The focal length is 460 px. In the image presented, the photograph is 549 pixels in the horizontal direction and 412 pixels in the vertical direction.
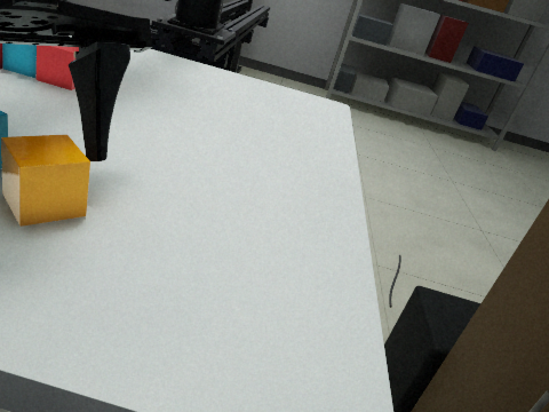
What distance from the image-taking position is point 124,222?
29.0cm

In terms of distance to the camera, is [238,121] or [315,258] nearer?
[315,258]

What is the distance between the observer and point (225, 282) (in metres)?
0.267

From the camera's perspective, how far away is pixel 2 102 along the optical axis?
0.396 m

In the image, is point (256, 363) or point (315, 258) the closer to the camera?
point (256, 363)

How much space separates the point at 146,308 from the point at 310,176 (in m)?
0.240

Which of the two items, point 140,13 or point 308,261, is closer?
point 308,261

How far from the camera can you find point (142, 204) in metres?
0.314

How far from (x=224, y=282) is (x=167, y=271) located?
1.33 inches

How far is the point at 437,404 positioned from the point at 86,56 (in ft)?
3.303

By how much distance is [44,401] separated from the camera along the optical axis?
0.607 ft

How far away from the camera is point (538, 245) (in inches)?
32.70

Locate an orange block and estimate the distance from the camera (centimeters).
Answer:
(42, 167), 24.8 centimeters

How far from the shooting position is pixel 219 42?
74.0 centimetres

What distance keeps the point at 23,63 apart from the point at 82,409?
0.403 m

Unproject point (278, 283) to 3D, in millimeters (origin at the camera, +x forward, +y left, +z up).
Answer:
(280, -2, -47)

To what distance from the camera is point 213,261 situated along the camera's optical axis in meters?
0.281

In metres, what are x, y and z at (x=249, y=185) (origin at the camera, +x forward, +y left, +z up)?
(0.384, 0.021, 0.017)
